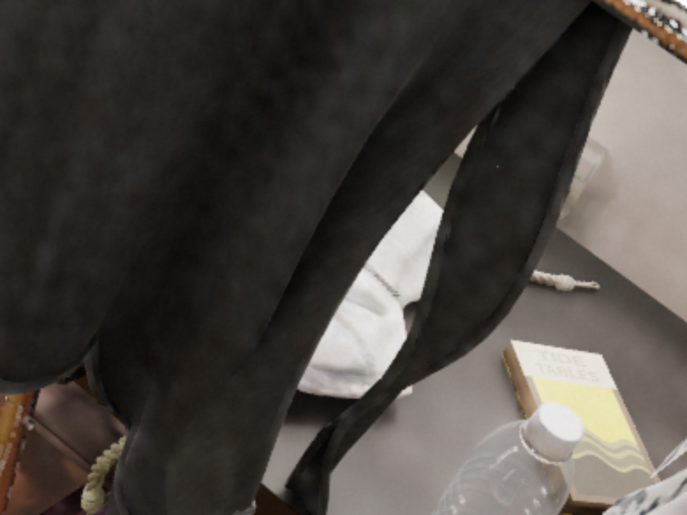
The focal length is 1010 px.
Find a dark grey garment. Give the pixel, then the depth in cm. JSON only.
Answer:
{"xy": [162, 253], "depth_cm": 51.7}

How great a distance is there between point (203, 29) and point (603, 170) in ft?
3.699

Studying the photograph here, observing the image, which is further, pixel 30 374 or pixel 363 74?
pixel 30 374

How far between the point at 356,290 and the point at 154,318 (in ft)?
0.984

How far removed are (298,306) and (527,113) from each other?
0.143 metres

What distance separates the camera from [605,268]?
1095 mm

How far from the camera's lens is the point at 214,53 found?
0.435 meters

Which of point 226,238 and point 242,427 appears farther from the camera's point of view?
point 242,427

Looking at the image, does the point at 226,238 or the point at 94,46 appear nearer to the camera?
the point at 94,46

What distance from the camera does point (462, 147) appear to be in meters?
1.570

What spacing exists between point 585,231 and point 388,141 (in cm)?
109.5

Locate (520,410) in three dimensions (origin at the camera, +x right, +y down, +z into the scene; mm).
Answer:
(153, 131, 856)

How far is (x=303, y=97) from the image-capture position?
430 mm

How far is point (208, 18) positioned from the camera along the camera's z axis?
16.48 inches

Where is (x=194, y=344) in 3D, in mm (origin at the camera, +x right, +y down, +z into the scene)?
(-75, 44, 513)

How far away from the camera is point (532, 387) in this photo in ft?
2.810

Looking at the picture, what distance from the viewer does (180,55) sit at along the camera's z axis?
0.424 metres

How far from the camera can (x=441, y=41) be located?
43.5cm
